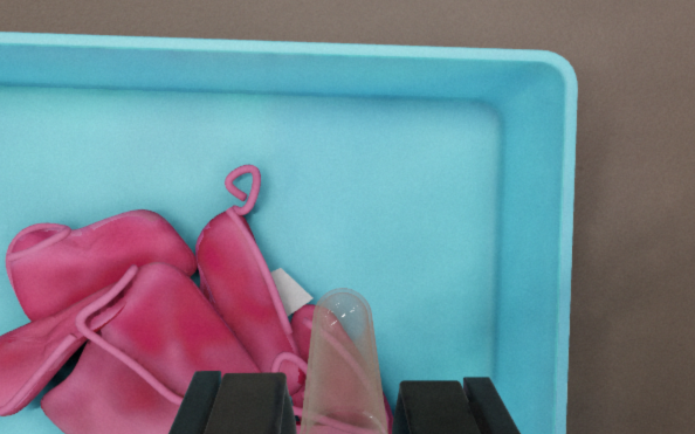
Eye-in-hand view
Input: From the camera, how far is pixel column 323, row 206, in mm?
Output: 455 millimetres
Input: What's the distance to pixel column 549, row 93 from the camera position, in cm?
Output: 38.6 centimetres
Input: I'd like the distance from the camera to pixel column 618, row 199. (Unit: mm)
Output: 461 millimetres
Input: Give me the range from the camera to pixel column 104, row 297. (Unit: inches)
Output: 16.3 inches
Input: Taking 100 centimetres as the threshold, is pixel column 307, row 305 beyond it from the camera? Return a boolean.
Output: False
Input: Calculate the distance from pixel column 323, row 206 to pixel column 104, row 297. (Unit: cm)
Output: 10.6 centimetres
